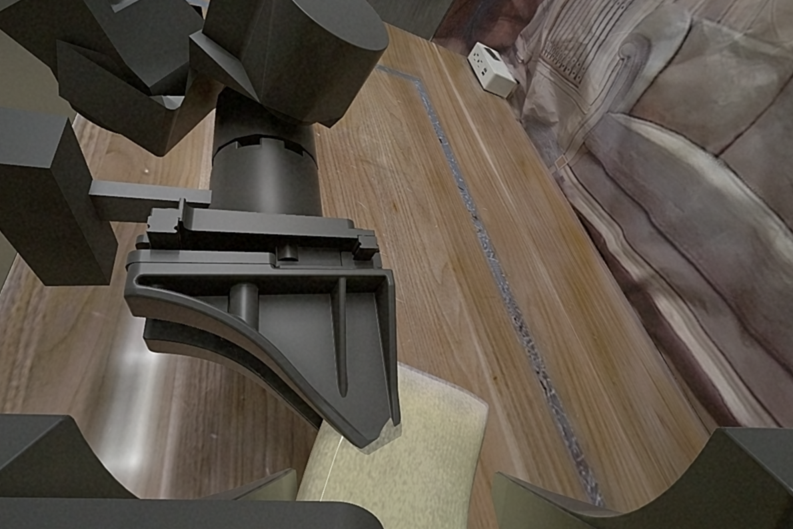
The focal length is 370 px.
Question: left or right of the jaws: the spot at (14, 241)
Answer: left

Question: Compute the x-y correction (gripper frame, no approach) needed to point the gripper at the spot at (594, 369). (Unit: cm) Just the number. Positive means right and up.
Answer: [24.7, -17.6]

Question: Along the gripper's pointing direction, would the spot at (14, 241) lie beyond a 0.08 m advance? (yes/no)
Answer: No

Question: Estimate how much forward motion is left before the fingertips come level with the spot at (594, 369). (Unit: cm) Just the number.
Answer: 29.3

